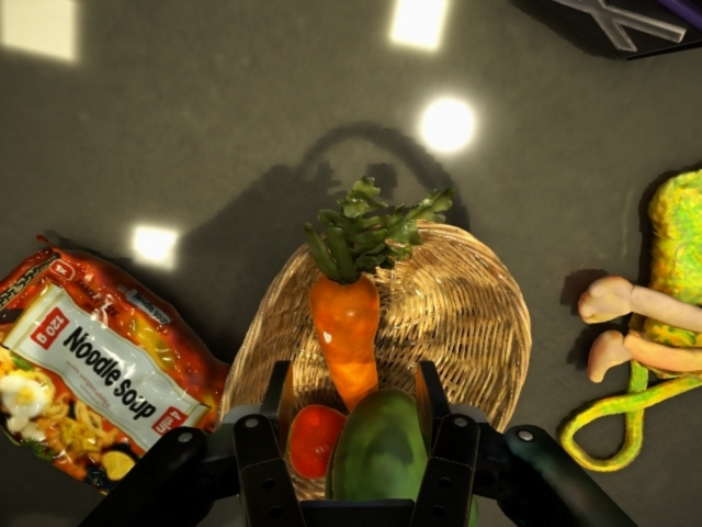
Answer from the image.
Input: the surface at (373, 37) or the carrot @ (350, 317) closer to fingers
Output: the carrot @ (350, 317)
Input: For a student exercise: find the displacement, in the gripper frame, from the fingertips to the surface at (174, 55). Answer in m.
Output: left 0.101 m, up 0.138 m, forward 0.113 m
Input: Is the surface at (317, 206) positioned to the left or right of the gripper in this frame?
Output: left
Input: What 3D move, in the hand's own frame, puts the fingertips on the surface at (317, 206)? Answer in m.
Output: left 0.022 m, up 0.051 m, forward 0.112 m
